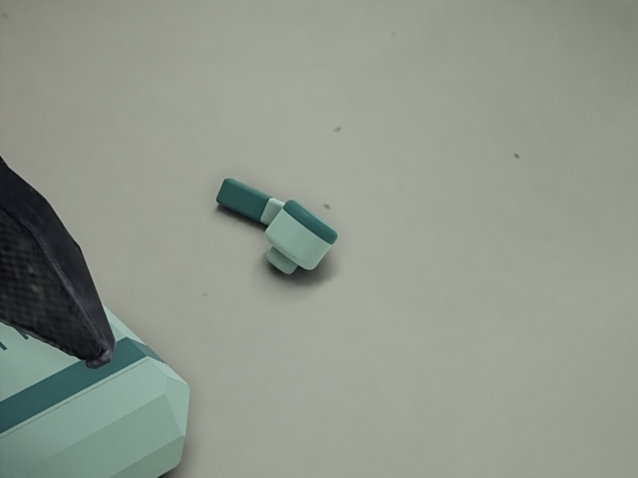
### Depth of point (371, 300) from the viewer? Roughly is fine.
37 cm.

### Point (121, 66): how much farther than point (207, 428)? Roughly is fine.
8 cm.

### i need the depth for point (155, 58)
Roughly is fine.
42 cm.

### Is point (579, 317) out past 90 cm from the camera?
Nope.

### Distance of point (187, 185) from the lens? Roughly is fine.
38 cm.

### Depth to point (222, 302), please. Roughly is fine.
36 cm.

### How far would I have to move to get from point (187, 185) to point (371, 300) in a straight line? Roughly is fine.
5 cm.

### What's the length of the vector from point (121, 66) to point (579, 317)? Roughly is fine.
13 cm.

